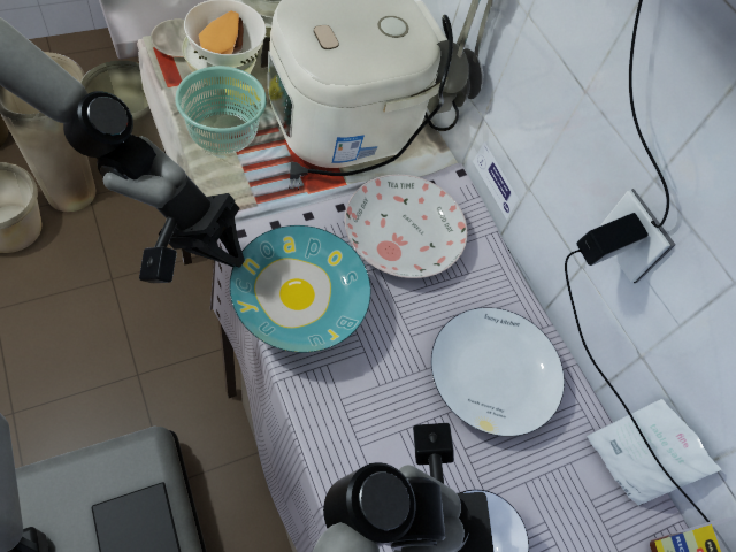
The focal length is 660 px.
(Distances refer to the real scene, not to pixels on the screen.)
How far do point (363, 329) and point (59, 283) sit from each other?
1180mm

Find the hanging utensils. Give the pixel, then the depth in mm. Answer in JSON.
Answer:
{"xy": [469, 67], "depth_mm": 1041}

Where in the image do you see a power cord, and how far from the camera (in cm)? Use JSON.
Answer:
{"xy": [301, 171], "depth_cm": 110.1}

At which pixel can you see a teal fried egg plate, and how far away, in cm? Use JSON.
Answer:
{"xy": [293, 285], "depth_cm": 95.4}

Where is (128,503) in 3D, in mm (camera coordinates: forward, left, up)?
(1380, 499, -473)

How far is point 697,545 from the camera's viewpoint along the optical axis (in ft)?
2.578

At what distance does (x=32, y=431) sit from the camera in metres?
1.612

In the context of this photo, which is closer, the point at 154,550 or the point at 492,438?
the point at 492,438

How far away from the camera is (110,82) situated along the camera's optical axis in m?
1.907

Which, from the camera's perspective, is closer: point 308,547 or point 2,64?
point 2,64

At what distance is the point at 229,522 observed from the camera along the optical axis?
5.164 feet

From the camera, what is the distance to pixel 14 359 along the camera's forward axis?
1.693 meters

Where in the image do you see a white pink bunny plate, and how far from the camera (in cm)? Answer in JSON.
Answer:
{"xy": [412, 225], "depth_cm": 108.5}

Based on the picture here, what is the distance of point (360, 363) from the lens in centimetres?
95.9

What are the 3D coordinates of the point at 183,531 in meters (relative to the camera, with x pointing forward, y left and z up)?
(1.378, 0.383, -0.531)

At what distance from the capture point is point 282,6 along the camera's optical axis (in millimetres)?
1017

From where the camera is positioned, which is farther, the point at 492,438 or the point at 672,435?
the point at 492,438

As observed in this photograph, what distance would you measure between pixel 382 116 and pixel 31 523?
107.2 cm

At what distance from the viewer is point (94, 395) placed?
167.8 cm

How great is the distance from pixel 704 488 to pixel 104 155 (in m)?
0.860

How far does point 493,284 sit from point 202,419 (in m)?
0.949

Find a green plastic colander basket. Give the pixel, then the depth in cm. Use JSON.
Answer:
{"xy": [206, 73], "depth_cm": 109.6}
